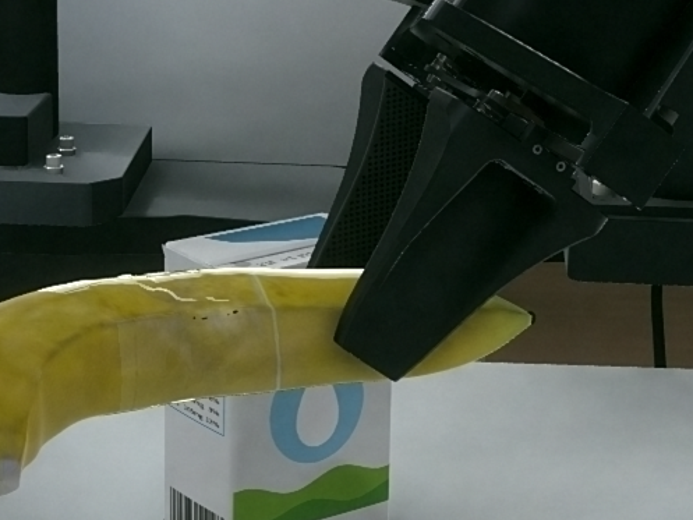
Q1. What's the range from the camera to the point at (x=17, y=3)?
A1. 1096 millimeters.

Q2. I'm checking: the point at (x=550, y=434) further than 400 millimeters from the camera?
A2. Yes.

Q3. I'd like the distance from the camera to the point at (x=261, y=59).
A3. 1403 millimeters.

Q4. Which has the lower depth value, the point at (x=31, y=510) or the point at (x=617, y=254)?
A4. The point at (x=31, y=510).

Q5. Report the depth value at the point at (x=165, y=169).
A5. 1148 millimeters.

Q6. Checking: how far is the point at (x=244, y=140) from my camera right now?
A6. 1209 millimeters.

Q7. Give the 3D distance separating the point at (x=617, y=254) and the point at (x=17, y=3).
A7. 322 millimeters.

Q8. Between the point at (x=550, y=434) and the point at (x=31, y=510), how far is it?
A8. 201 millimeters.

